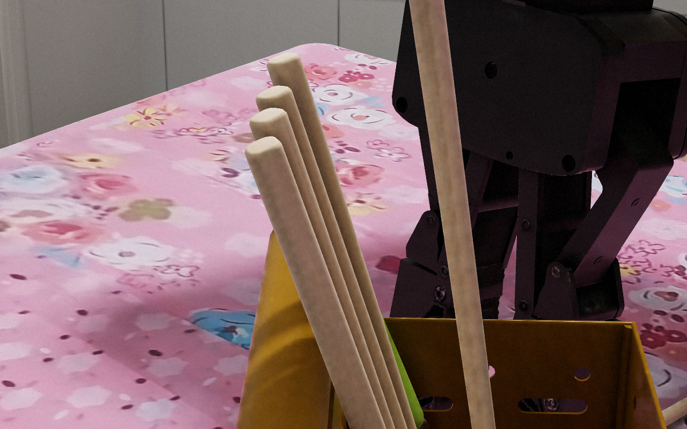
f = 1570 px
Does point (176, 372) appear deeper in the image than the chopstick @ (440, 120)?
Yes
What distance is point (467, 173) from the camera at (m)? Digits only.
0.504
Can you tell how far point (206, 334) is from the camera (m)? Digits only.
0.675
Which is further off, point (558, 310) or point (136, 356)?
point (136, 356)
